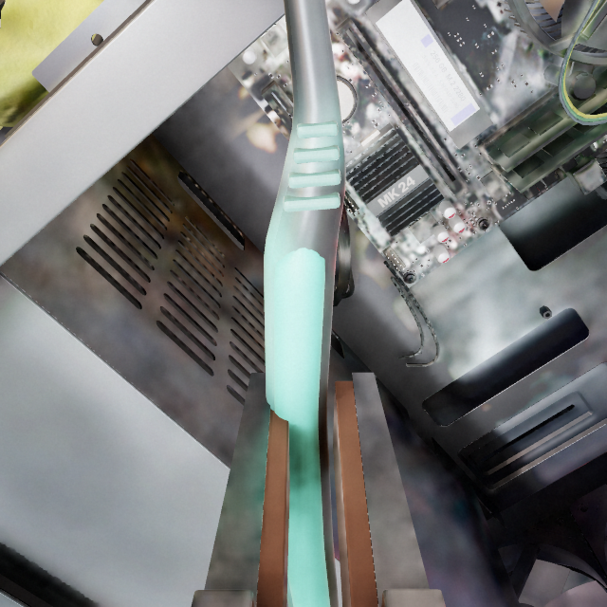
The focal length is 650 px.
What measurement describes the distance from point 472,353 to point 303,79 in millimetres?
322

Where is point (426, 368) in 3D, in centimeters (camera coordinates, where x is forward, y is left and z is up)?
(38.5, -7.2, -3.8)

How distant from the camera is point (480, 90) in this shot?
302 millimetres

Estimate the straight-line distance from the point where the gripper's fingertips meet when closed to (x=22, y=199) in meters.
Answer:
0.071

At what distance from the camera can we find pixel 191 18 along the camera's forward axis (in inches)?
4.58

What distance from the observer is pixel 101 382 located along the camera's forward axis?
6.57 inches

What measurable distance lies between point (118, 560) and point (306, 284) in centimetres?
14.6

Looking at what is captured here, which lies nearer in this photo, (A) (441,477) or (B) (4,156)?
(B) (4,156)

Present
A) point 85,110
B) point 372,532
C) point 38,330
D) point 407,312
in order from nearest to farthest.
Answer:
1. point 372,532
2. point 85,110
3. point 38,330
4. point 407,312

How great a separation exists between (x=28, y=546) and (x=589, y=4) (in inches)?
10.69

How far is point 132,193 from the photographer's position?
0.247m

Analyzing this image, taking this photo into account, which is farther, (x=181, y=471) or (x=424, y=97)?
(x=424, y=97)

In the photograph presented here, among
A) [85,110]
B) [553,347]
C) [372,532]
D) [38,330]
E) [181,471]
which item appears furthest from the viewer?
[553,347]

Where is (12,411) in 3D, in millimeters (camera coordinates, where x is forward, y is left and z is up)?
(169, 75, -28)

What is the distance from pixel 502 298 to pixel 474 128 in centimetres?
10.4

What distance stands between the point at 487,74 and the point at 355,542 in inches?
10.51

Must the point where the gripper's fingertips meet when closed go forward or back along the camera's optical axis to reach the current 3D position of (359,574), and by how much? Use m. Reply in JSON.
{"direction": "back", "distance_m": 0.039}

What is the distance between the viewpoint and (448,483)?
1.226 ft

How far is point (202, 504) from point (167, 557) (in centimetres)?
2.4

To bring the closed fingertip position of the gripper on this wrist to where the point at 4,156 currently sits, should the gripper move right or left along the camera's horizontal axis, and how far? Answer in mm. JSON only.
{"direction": "left", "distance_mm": 59}

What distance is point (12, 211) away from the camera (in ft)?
0.430

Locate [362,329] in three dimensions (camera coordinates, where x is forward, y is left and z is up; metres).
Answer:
(0.370, -0.033, -0.015)

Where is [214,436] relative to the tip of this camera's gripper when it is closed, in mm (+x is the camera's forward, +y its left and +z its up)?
(71, 27, -19)

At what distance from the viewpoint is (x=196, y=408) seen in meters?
0.188

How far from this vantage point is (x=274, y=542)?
0.081 meters

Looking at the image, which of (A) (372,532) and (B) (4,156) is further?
(B) (4,156)

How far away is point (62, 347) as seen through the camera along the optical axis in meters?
0.161
